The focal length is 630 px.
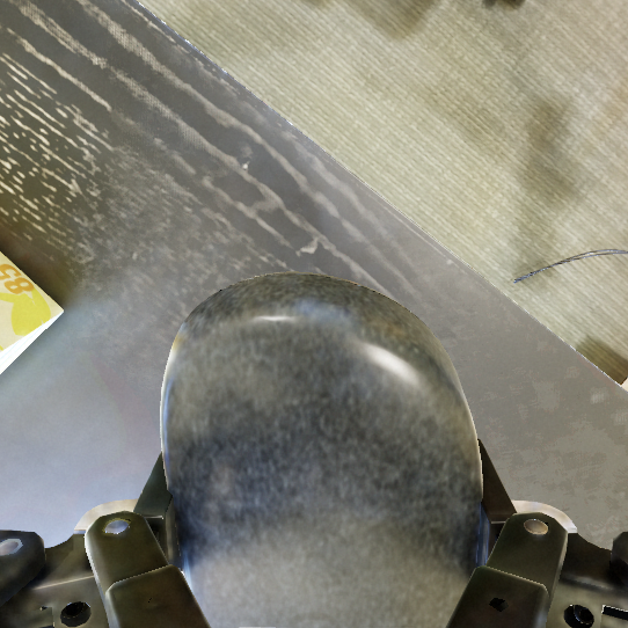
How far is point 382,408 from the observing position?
12.6cm

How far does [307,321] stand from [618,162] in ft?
3.394

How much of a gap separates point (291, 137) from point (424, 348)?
0.199m

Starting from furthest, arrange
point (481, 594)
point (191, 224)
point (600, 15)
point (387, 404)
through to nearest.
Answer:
point (600, 15)
point (191, 224)
point (387, 404)
point (481, 594)

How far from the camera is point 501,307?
1.062 ft

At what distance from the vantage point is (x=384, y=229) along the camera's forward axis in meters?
0.314

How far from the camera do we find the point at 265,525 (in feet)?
0.436

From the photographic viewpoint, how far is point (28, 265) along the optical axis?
322 mm

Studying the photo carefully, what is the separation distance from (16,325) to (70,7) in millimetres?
146

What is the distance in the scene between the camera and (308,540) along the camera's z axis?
13.2 cm

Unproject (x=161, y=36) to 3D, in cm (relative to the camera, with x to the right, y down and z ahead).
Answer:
(-7.0, -12.7, 29.2)

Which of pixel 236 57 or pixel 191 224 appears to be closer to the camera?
pixel 191 224

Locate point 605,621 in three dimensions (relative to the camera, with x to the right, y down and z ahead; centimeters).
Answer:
(5.4, 5.7, 11.5)

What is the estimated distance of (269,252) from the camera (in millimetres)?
318

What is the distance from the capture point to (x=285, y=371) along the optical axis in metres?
0.126

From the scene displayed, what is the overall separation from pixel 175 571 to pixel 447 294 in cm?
24.5

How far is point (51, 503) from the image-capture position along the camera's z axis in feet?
1.178

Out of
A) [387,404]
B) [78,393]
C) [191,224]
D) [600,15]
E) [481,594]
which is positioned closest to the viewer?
[481,594]

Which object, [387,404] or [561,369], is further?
[561,369]

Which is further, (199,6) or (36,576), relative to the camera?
(199,6)

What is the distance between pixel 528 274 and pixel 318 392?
38.88 inches

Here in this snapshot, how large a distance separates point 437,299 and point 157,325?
146 mm

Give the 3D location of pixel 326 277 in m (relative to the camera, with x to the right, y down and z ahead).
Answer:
(0.003, -0.008, 0.140)
